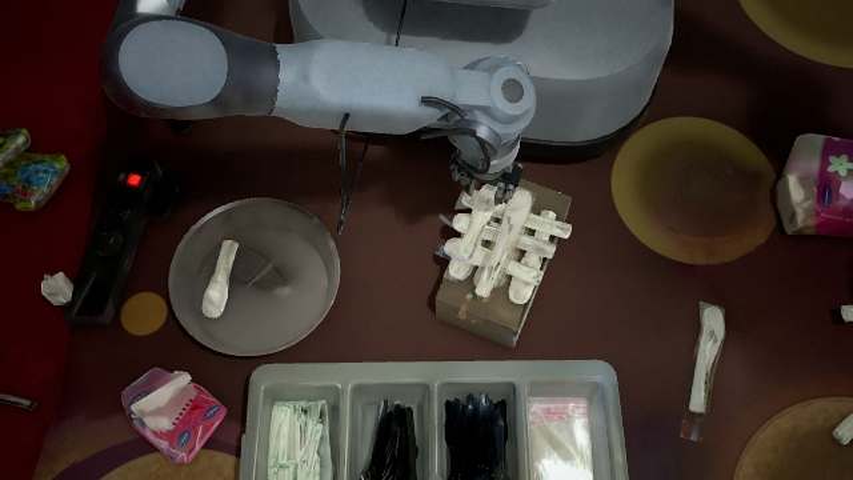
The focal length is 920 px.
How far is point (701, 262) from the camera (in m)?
1.445
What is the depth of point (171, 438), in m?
1.281
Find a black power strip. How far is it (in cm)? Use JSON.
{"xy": [117, 211], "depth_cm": 142.1}
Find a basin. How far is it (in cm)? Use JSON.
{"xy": [281, 239], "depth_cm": 145.6}
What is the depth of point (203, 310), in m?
1.394
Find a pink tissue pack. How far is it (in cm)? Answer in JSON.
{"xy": [183, 418], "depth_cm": 129.7}
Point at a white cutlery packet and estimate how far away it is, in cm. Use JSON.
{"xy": [212, 299], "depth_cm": 139.3}
